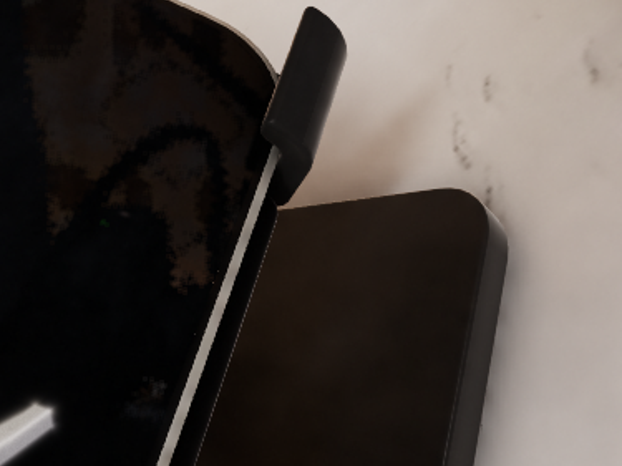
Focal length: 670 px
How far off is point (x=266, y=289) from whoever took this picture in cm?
11.9 cm
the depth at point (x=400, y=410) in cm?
9.0 cm
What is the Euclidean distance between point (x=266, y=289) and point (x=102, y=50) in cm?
5.8 cm
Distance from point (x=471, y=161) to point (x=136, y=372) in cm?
7.2 cm
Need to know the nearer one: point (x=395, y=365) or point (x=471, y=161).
point (x=395, y=365)
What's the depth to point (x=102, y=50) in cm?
7.1 cm
